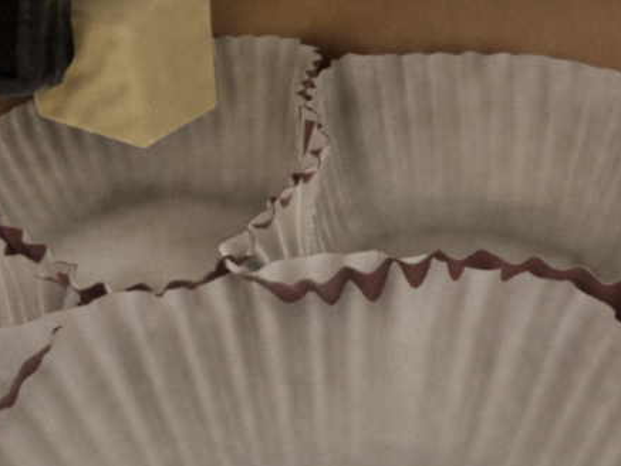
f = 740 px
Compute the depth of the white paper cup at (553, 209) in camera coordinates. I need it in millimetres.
Roughly 127 millimeters.
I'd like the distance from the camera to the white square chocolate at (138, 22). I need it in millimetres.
Roughly 93 millimeters.
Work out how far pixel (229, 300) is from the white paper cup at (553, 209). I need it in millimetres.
Roughly 69 millimeters.
